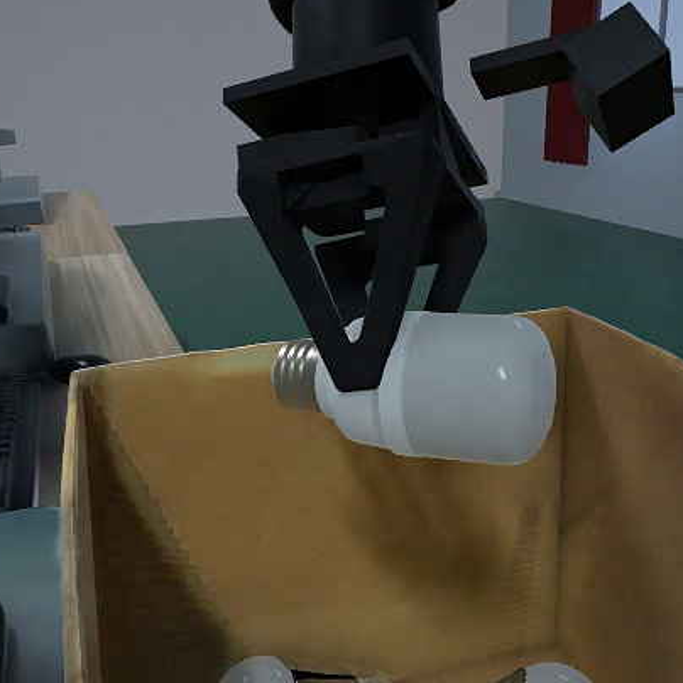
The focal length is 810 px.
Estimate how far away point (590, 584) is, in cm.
51.7
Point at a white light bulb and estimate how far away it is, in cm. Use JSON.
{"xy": [474, 403], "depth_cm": 23.8}
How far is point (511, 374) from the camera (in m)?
0.236
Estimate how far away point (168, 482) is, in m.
0.454
